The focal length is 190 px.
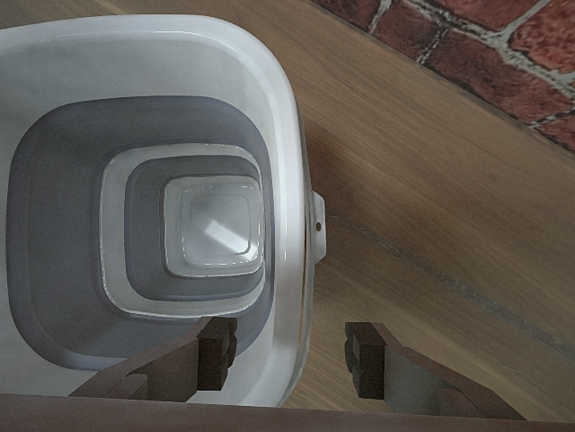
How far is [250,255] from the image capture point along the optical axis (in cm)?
29.5

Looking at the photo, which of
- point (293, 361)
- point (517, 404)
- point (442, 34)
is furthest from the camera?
point (517, 404)

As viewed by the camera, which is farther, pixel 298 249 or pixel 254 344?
pixel 254 344

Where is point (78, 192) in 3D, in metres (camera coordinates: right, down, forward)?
(-0.200, -0.023, 0.178)

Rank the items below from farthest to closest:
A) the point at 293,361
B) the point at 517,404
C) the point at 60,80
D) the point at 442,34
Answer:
the point at 517,404 → the point at 442,34 → the point at 60,80 → the point at 293,361

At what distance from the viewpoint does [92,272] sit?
0.612 ft

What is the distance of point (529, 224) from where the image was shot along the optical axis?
28.7 cm

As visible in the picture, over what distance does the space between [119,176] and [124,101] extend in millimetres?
101

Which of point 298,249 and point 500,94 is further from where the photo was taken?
point 500,94

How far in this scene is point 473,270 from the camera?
0.945ft

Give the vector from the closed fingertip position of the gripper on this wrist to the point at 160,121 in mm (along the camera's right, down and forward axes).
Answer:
(-113, -134, 81)

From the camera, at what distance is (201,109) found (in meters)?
0.149

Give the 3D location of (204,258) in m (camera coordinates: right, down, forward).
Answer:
(-0.133, 0.068, 0.296)

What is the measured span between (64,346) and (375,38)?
1.727 feet

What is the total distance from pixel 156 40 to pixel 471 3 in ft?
1.130

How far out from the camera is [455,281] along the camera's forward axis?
288mm

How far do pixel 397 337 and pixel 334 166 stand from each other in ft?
0.933

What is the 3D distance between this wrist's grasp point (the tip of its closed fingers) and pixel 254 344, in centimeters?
6.5

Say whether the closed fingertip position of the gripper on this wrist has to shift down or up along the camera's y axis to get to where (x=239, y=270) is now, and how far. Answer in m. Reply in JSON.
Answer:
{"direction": "down", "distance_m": 0.029}

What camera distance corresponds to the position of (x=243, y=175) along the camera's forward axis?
26.8cm

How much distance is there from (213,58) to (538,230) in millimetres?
480

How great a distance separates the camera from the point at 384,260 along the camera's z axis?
0.292m

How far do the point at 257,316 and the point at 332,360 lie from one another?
219 mm

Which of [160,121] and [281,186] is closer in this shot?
[281,186]

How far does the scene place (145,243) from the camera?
9.50 inches

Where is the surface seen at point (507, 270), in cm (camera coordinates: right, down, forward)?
(33.9, 8.4, 28.7)

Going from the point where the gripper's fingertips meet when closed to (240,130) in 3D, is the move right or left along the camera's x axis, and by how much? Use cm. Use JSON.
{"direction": "left", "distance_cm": 4.2}
